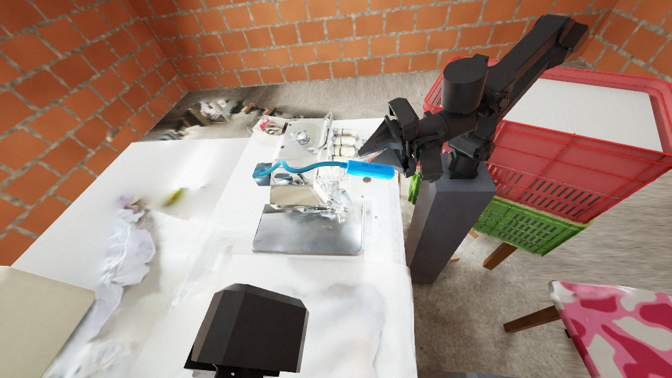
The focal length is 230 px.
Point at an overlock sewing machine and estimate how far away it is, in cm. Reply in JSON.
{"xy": [310, 197], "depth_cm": 39.3}
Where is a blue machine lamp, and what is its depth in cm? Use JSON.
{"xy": [381, 174], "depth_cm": 35.5}
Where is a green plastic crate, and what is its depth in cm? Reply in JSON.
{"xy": [522, 231], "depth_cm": 83.3}
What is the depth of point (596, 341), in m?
0.598
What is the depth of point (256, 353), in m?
0.120
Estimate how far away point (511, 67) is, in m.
0.392
